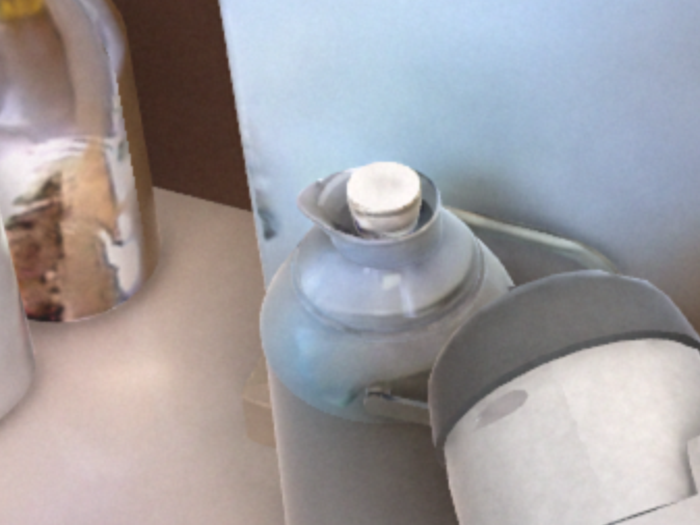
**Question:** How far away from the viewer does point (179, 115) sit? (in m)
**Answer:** Approximately 1.54 m

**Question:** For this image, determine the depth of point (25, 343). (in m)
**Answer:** Approximately 1.44 m

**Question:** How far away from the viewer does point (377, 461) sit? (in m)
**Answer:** Approximately 1.10 m

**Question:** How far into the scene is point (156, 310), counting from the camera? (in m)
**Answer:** Approximately 1.51 m

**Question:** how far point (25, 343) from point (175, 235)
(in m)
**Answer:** Approximately 0.19 m

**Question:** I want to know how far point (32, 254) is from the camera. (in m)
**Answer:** Approximately 1.45 m

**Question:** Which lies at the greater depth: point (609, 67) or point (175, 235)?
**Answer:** Point (175, 235)

